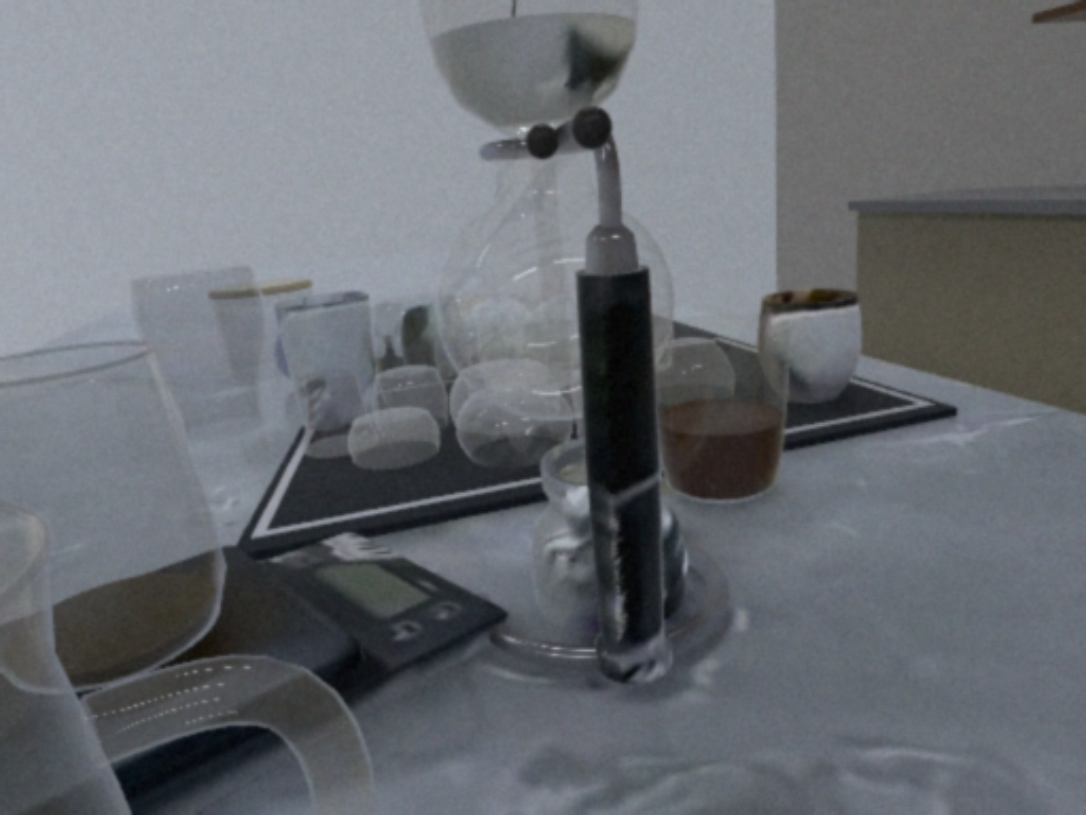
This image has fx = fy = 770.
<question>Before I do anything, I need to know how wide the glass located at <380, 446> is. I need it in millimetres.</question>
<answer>around 58 millimeters</answer>
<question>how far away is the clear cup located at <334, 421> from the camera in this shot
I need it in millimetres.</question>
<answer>around 525 millimeters</answer>
